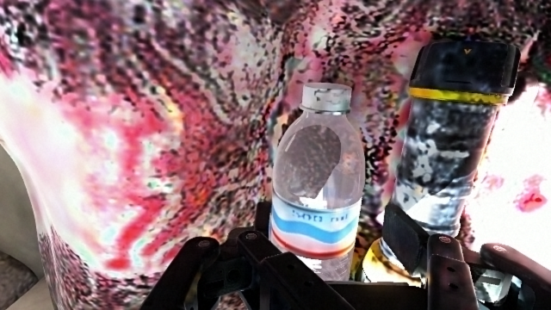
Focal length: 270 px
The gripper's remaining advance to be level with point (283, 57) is 1.0 in.
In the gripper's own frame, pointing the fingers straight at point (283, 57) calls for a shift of 1.0 in to the left and 3.7 in up.
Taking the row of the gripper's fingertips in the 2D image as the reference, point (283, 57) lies above it.
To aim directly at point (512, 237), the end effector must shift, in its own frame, down.
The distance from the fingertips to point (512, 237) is 5.4 in.
